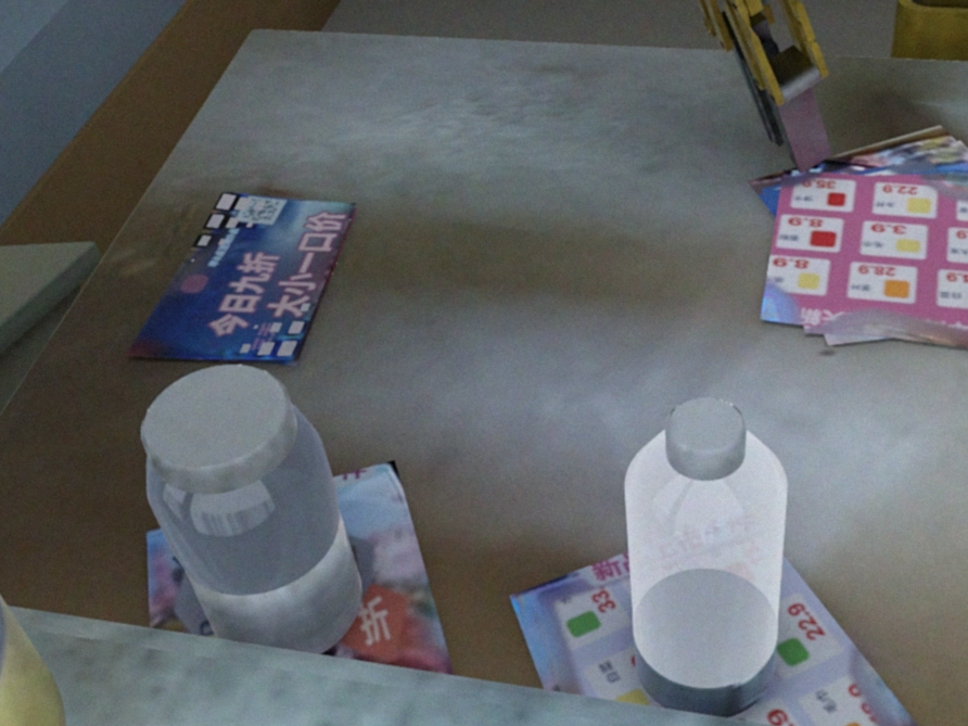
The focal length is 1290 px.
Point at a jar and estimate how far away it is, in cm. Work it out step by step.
Position in the image: (301, 558)
Edge pixels: (185, 572), (340, 516)
Span in the image = sqrt((340 - 185)^2 + (572 - 516)^2) = 165 px
Physical span: about 6.6 cm
Depth = focal length * physical span / span in the image = 1290 * 6.6 / 165 = 51.6 cm
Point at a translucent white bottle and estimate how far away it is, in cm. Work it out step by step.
Position in the image: (687, 562)
Edge pixels: (630, 573), (781, 575)
Span in the image = sqrt((781 - 630)^2 + (575 - 573)^2) = 151 px
Physical span: about 5.6 cm
Depth = focal length * physical span / span in the image = 1290 * 5.6 / 151 = 47.8 cm
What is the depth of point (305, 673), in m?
0.37
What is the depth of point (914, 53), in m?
0.93
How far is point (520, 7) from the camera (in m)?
2.45
